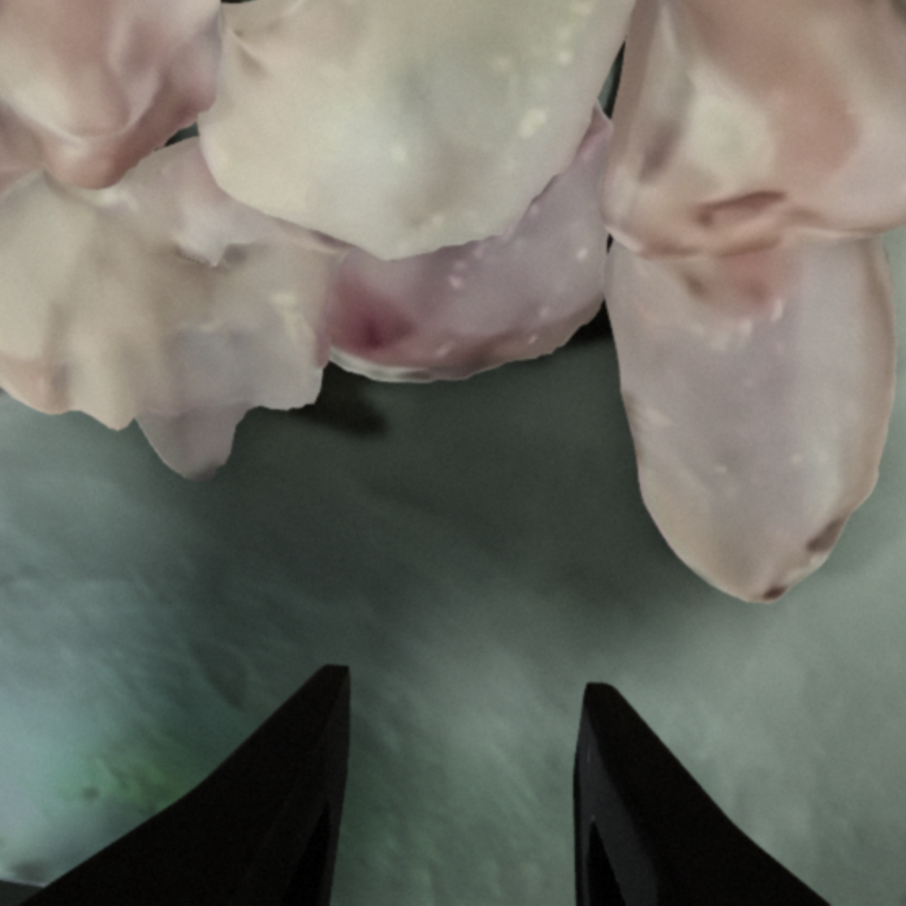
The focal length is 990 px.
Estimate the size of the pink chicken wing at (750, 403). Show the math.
Actual size ≈ 6.8 cm
Endpoints: (749, 253), (753, 602)
Apparent size = sqrt((753 - 749)^2 + (602 - 253)^2) = 349 px
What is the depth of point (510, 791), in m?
0.248
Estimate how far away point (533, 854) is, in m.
0.253
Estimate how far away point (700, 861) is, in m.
0.071
